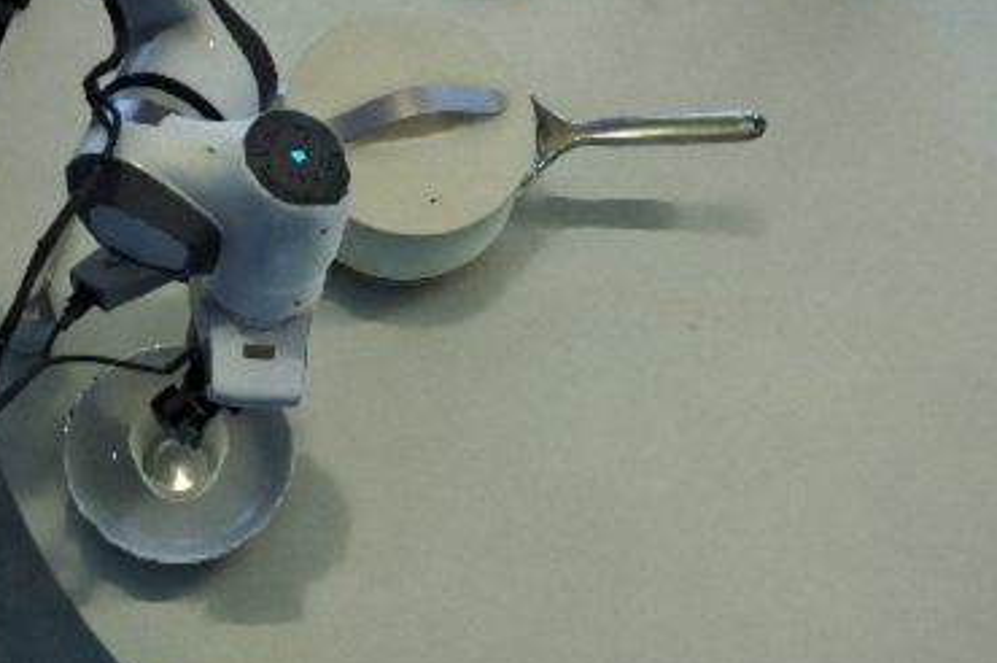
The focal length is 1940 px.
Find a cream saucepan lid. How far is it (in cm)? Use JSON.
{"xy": [410, 152], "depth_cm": 152.7}
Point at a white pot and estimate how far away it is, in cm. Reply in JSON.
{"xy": [626, 133], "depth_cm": 156.2}
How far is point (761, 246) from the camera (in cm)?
168.2
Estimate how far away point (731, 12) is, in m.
1.749
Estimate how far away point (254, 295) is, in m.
1.276
